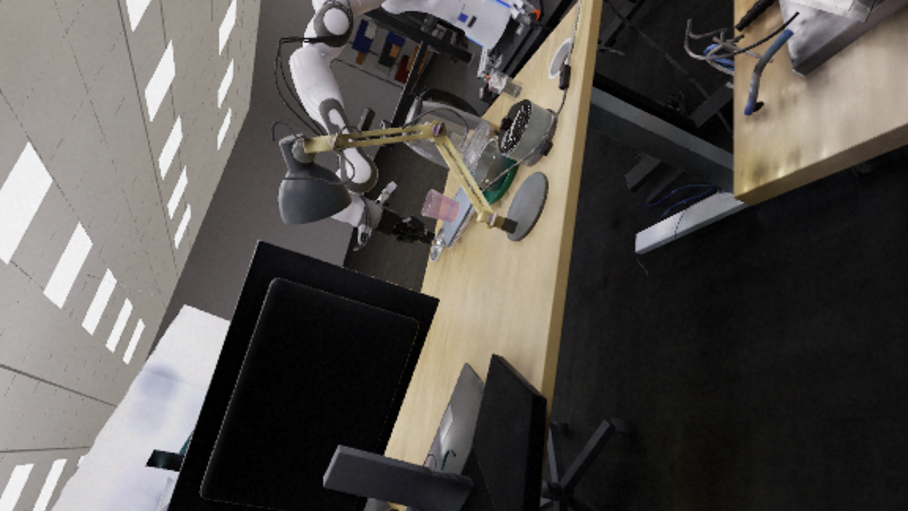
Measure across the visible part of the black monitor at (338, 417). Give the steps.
True size: about 48.9 cm
Edges: (211, 375), (469, 462)
Apparent size = sqrt((469 - 211)^2 + (462 - 375)^2) = 272 px
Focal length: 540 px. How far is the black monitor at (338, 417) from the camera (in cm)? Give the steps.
Depth = focal length * true size / apparent size = 540 * 48.9 / 272 = 97.1 cm
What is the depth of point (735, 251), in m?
1.568
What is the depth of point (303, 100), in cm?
146.1
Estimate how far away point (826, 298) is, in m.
1.269
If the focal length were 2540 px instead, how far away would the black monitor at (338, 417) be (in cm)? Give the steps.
Depth = focal length * true size / apparent size = 2540 * 48.9 / 272 = 456.6 cm
